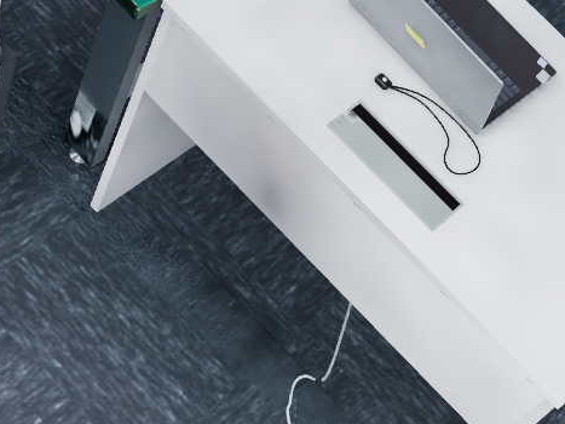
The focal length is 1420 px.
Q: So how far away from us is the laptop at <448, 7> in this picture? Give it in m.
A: around 2.74 m
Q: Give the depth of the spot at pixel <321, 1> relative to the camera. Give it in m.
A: around 2.68 m
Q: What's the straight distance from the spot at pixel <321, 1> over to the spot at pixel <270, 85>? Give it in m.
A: around 0.23 m
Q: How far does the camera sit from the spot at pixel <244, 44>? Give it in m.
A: around 2.57 m
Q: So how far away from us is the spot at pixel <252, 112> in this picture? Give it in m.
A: around 2.57 m
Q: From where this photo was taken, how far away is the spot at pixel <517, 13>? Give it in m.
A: around 2.81 m
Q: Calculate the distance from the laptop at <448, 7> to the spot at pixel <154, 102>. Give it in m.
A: around 0.62 m
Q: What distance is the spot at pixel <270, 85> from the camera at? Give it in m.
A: around 2.55 m
